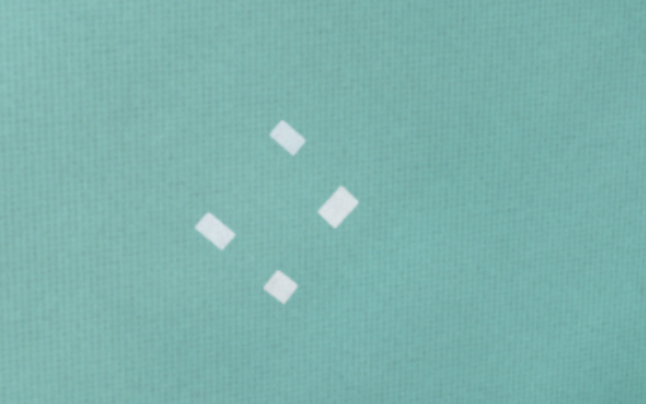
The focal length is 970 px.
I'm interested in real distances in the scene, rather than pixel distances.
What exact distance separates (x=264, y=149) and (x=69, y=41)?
0.164 ft

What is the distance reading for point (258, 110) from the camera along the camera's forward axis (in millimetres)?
234

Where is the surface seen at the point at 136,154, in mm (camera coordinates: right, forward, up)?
(-43, 230, 11)

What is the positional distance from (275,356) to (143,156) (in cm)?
5.8

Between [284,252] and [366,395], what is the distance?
42mm

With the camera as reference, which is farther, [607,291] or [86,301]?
[607,291]

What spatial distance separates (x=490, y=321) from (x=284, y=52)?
85 millimetres

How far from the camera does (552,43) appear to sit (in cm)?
24.4

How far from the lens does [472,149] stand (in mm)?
243

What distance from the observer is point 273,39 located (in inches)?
9.17

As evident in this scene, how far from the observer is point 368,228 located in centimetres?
24.0

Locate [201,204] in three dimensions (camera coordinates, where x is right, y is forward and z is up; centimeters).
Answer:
(-2.9, 23.3, -0.1)

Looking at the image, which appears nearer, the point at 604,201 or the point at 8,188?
the point at 8,188

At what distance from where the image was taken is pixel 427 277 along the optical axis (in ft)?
0.798

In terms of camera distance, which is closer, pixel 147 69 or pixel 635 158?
pixel 147 69

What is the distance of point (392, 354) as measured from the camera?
0.243 metres

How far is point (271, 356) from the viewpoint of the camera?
0.239 meters

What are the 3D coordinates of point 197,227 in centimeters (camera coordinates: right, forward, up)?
(-3.0, 23.3, -0.6)

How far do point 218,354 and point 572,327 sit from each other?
3.64 inches

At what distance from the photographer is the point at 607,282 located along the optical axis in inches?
9.88

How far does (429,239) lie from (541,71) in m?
0.051
